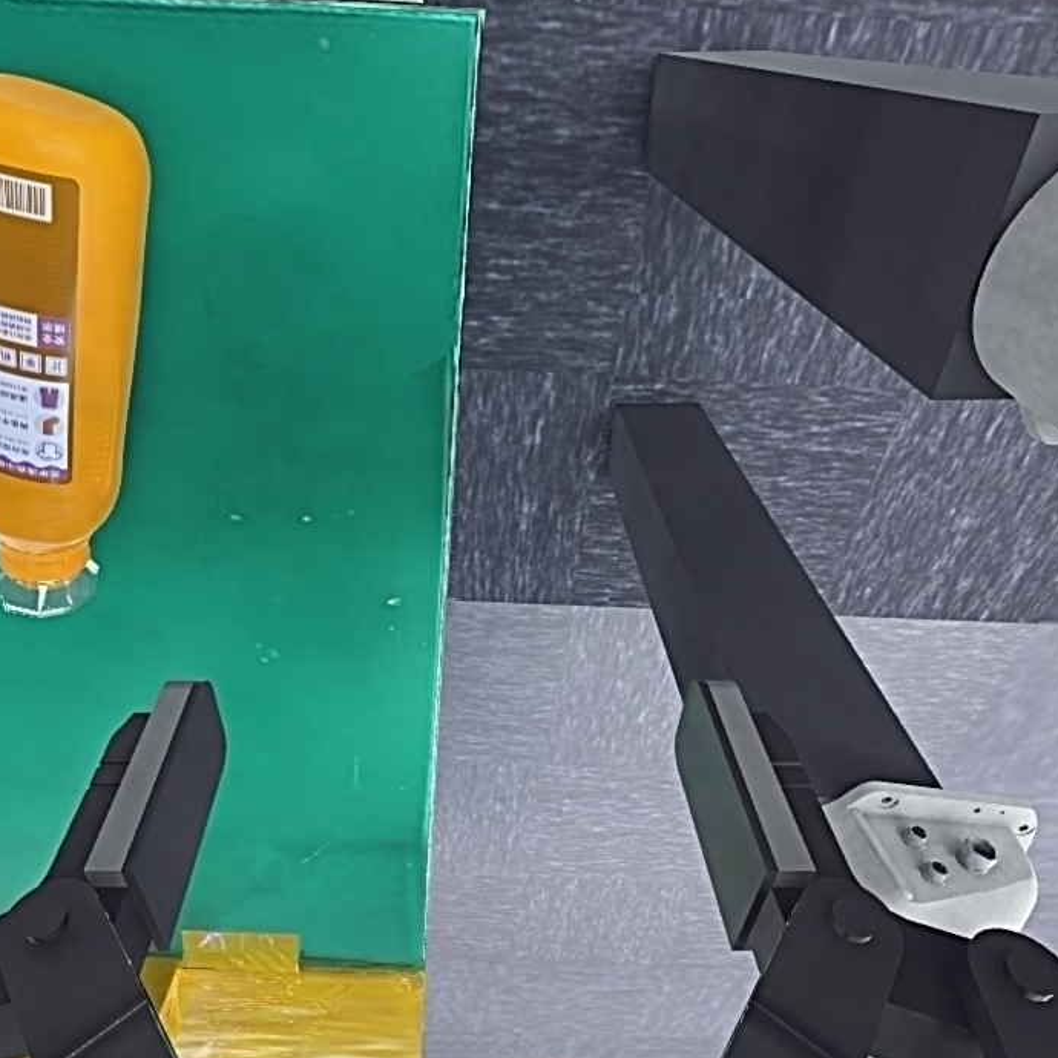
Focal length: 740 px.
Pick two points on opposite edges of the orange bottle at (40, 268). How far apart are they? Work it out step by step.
Real size ≈ 26.6 cm
Edge pixels: (40, 81), (40, 580)
Apparent size = 580 - 81 = 499 px
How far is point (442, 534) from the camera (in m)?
0.50
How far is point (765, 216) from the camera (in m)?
0.63
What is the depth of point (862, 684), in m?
0.72
